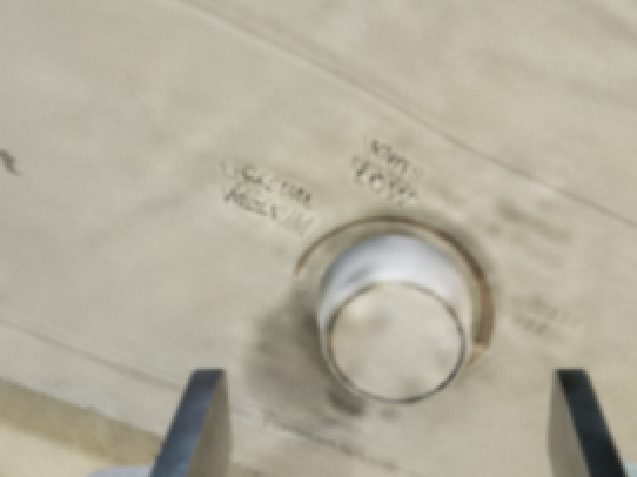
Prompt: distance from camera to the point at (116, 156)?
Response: 196 millimetres.

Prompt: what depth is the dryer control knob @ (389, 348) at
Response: 189 millimetres.

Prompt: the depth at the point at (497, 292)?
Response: 202 millimetres.

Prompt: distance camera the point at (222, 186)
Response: 197 millimetres.

